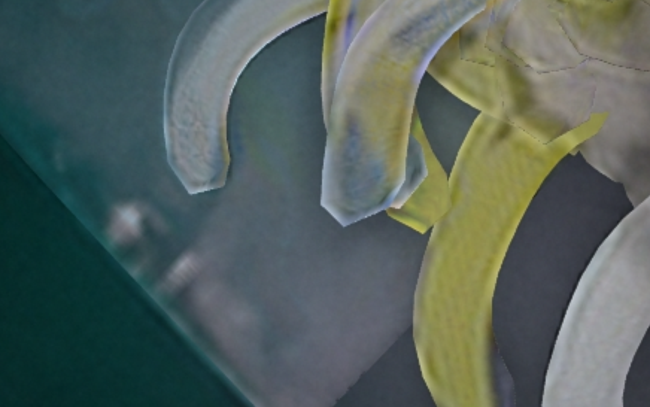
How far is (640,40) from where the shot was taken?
0.109 m

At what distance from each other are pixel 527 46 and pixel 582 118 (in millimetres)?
17

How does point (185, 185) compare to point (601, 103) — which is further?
point (185, 185)

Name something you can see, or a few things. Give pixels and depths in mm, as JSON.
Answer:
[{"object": "translucent curved strip", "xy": [363, 179], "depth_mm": 114}, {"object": "yellow curved strip", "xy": [504, 161], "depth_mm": 117}]

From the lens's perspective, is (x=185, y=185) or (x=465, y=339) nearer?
(x=465, y=339)

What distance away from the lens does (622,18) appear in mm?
110

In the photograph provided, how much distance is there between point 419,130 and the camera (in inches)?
4.67

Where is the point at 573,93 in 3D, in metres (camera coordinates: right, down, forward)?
(0.047, -0.021, 0.113)

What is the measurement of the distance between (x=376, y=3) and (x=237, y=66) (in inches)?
1.29

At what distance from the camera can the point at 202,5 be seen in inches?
5.38

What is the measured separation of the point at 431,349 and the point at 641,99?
60 millimetres

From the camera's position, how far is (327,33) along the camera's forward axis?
4.85 inches

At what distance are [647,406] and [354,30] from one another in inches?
3.48

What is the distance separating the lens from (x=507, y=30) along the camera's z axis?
0.115 m

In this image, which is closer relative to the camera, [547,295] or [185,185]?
[547,295]

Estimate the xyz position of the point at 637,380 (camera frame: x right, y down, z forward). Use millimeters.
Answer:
(56, 32, 108)

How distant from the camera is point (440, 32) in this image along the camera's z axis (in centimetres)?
11.8

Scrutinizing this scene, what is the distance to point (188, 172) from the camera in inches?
5.28
